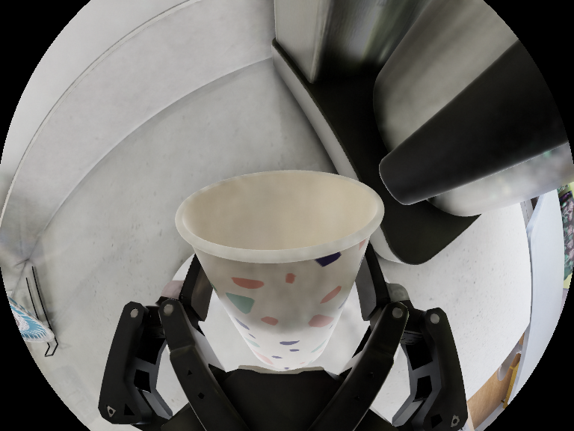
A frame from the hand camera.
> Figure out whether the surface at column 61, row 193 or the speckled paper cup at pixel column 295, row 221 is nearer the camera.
The speckled paper cup at pixel column 295, row 221
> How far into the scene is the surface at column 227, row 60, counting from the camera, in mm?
168 mm
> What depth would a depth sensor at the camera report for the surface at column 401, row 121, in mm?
98 mm
